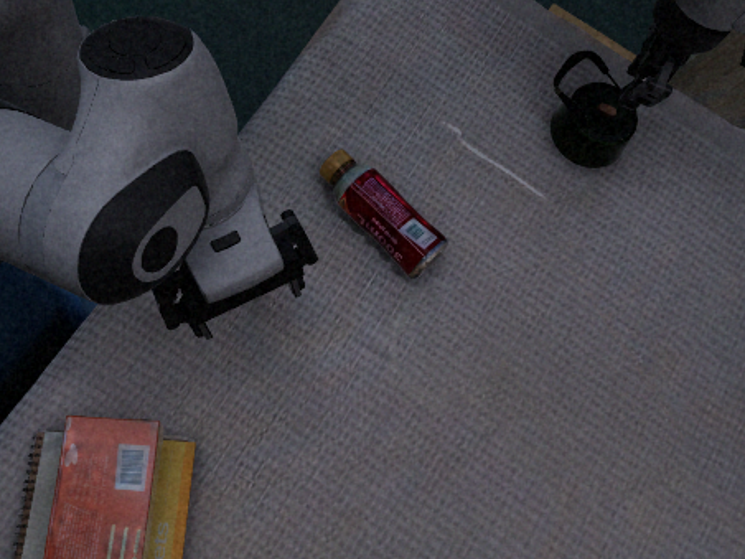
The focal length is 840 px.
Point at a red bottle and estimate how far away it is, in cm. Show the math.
Position in the image: (409, 236)
Endpoints: (339, 169), (433, 263)
Span in the image = sqrt((433 - 339)^2 + (263 - 169)^2) = 133 px
Physical span ≈ 14.8 cm
Distance = focal length * physical span / span in the image = 840 * 14.8 / 133 = 93.5 cm
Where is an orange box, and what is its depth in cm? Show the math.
Position in the image: (88, 556)
Endpoints: (51, 508), (151, 521)
Span in the image = sqrt((151 - 51)^2 + (521 - 508)^2) = 101 px
Physical span ≈ 9.0 cm
Distance = focal length * physical span / span in the image = 840 * 9.0 / 101 = 74.9 cm
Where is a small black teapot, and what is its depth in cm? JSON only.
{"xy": [595, 154], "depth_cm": 100.4}
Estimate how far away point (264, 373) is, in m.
0.898
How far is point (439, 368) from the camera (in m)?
0.930
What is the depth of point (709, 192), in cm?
105.5
